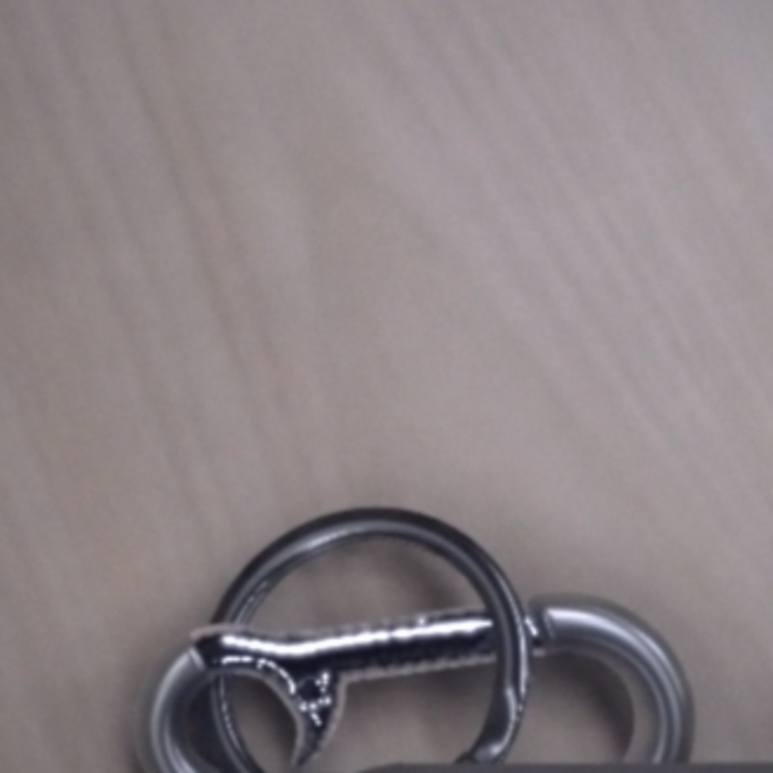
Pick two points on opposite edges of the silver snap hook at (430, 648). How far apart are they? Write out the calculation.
True span ≈ 4.4 cm
Opposite edges: (139, 694), (641, 616)
Span in pixels = √((641 − 139)² + (694 − 616)²) = 508 px
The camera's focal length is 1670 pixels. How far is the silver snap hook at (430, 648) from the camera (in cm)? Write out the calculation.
Depth = focal length × true span ÷ span in pixels = 1670 × 4.4 ÷ 508 = 14.5 cm
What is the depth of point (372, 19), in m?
0.159
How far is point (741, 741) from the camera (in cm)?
15.3
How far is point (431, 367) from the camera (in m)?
0.156
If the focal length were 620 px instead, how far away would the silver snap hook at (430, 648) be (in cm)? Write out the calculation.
Depth = focal length × true span ÷ span in pixels = 620 × 4.4 ÷ 508 = 5.4 cm
